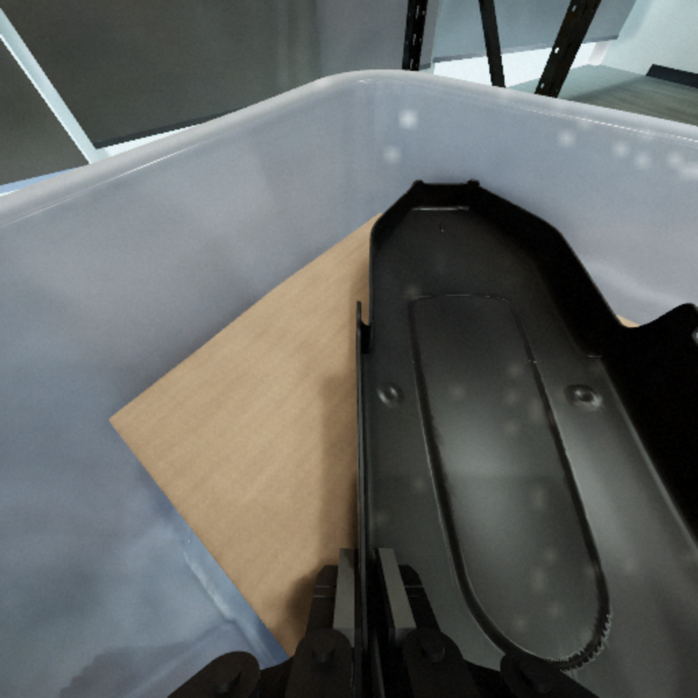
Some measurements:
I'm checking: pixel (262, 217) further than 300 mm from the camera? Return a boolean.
false
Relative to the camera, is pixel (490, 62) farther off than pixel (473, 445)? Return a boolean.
true
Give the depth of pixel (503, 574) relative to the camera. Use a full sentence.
From the viewpoint of this photo, pixel (503, 574) is 114 mm away.
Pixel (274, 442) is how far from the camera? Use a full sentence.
The camera is separated from pixel (274, 442) by 154 mm.
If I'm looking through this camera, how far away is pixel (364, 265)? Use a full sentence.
Pixel (364, 265) sits 228 mm from the camera.
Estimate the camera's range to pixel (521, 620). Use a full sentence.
The distance between the lens and pixel (521, 620) is 106 mm.
